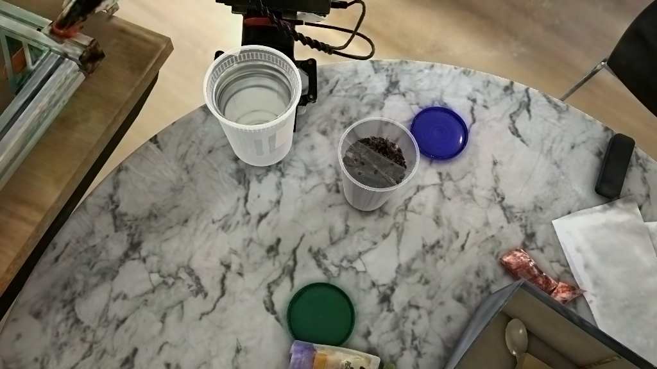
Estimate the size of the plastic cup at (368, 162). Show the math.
True span ≈ 10.8 cm
Edges: (343, 186), (406, 128)
Span in pixels = √((406 − 343)² + (186 − 128)²) = 86 px
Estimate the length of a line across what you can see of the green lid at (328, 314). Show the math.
True span ≈ 8.8 cm
Edges: (287, 308), (355, 318)
Span in pixels = √((355 − 287)² + (318 − 308)²) = 69 px
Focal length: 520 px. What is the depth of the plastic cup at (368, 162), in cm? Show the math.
Distance from the camera = focal length × true span / span in pixels = 520 × 10.8 / 86 = 65.3 cm
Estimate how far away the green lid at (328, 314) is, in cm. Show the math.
Distance from the camera = focal length × true span / span in pixels = 520 × 8.8 / 69 = 66.3 cm
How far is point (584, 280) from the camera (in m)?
0.709
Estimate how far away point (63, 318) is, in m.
0.647
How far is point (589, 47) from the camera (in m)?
1.806
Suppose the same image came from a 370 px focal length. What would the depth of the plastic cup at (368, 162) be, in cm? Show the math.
Distance from the camera = focal length × true span / span in pixels = 370 × 10.8 / 86 = 46.5 cm
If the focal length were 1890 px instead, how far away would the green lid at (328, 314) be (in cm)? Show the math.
Distance from the camera = focal length × true span / span in pixels = 1890 × 8.8 / 69 = 241.0 cm
